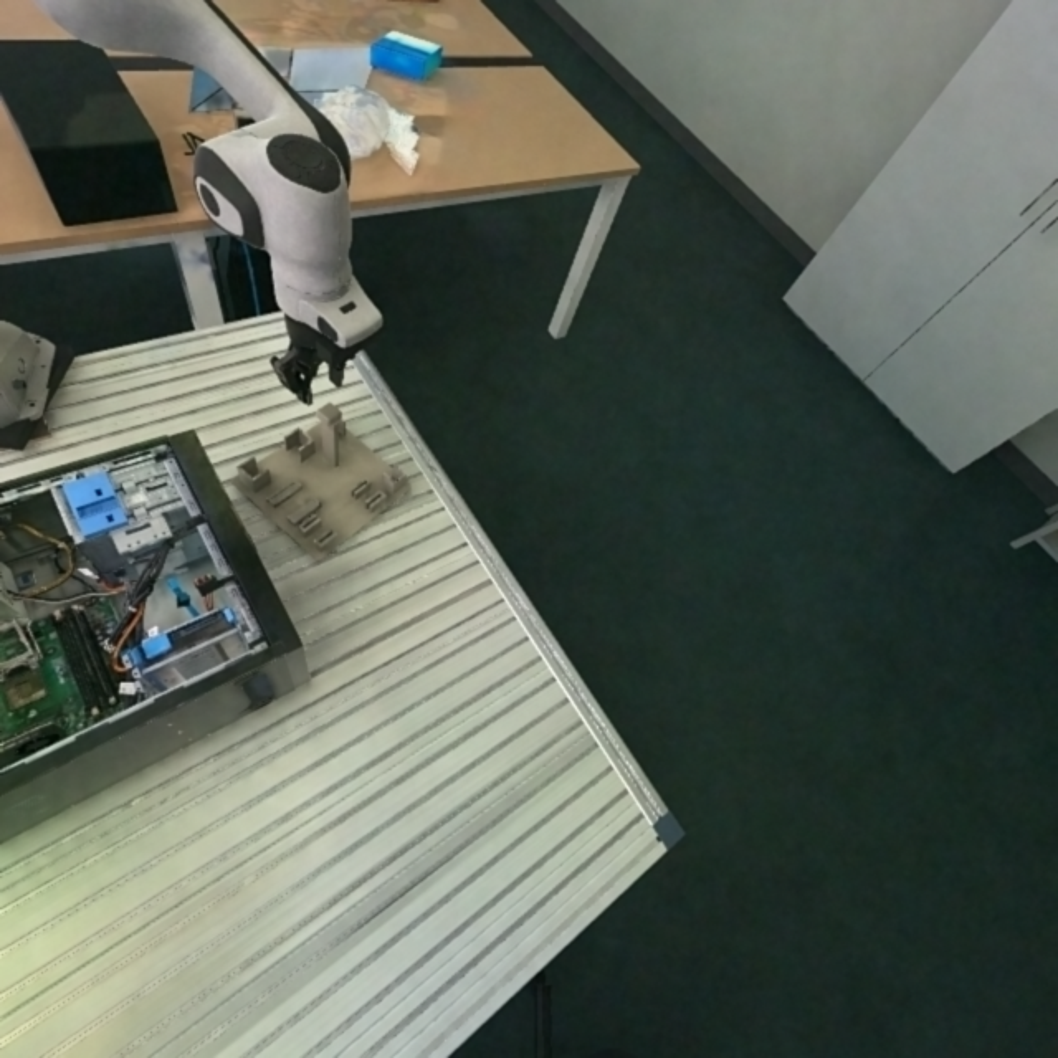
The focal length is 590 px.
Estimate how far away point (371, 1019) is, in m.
0.70
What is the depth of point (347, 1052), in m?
0.68
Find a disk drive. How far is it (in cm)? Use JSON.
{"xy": [142, 662], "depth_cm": 68.4}
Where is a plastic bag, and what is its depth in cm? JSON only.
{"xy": [356, 108], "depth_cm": 153.1}
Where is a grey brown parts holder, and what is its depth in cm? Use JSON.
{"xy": [311, 506], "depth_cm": 97.9}
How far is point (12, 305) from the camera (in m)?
1.93
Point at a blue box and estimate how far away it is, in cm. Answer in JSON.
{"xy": [394, 43], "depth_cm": 177.7}
